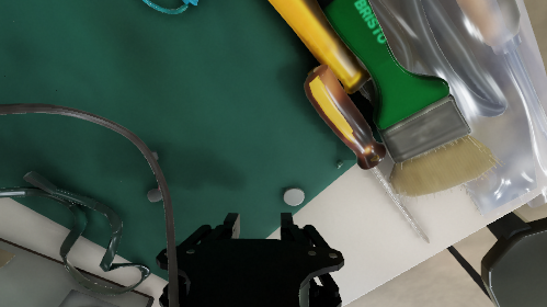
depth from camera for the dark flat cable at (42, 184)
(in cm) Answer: 23.3 cm
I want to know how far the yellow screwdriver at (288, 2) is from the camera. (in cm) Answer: 16.2 cm
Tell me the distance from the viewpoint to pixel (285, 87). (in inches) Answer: 8.2 in
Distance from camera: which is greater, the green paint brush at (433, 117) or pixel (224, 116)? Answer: pixel (224, 116)
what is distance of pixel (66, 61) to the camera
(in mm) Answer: 203 mm
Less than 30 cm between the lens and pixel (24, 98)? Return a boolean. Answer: true
